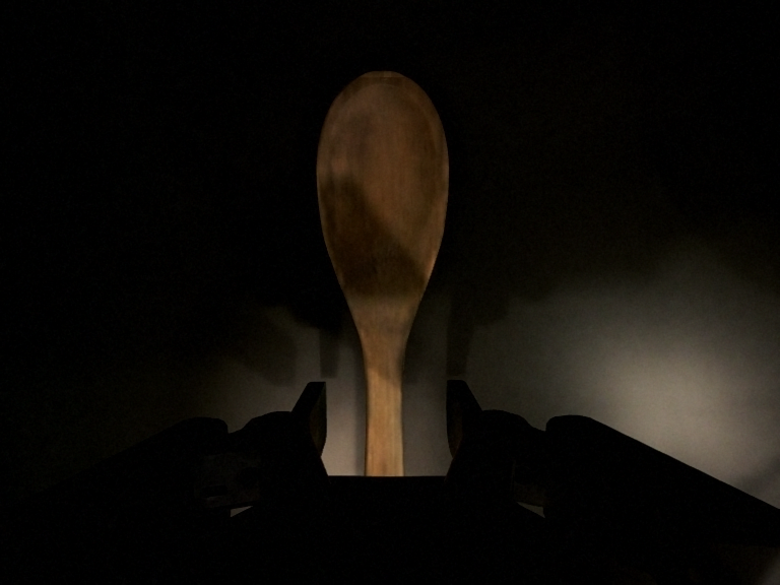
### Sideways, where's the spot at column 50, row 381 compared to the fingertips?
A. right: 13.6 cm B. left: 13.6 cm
B.

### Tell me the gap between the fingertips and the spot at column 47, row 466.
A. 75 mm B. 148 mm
B.

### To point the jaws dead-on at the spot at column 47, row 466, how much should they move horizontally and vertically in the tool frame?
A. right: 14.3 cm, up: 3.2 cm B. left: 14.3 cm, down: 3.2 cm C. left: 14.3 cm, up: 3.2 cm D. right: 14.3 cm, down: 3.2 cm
B.

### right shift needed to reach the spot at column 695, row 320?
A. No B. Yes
B.

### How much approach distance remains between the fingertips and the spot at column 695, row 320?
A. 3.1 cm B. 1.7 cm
B.

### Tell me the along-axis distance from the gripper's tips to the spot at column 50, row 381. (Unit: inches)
0.6 in.

